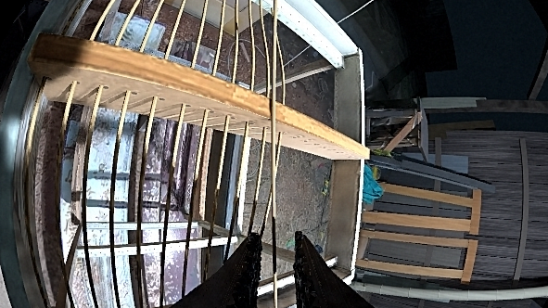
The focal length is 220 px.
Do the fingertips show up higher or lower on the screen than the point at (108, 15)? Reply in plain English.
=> In the camera image, the fingertips appear lower than the point at (108, 15).
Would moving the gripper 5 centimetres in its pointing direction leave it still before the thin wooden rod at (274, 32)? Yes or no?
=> no
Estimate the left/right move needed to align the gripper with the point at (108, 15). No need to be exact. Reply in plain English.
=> 15 centimetres left or so.
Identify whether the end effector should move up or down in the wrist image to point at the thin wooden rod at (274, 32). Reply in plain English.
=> Go up to aim at the thin wooden rod at (274, 32).
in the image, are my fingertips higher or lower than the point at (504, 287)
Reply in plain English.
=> In the image, the fingertips appear higher than the point at (504, 287).
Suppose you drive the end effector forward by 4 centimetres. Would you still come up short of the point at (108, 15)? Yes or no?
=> yes
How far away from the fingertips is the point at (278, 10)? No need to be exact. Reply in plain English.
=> That's about 15 centimetres.
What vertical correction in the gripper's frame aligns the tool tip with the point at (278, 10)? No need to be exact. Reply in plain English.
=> For the arm to point straight at the point at (278, 10), its up/down shift in the end effector's frame is 12 centimetres up.
